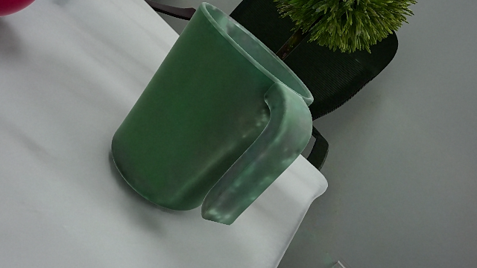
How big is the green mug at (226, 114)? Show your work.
Physical size ≈ 13.2 cm
Edge pixels: (165, 208), (269, 49)
Apparent size = √((269 − 165)² + (208 − 49)²) = 190 px
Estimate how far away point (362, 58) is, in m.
1.080
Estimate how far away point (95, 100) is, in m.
0.282
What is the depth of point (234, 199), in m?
0.195
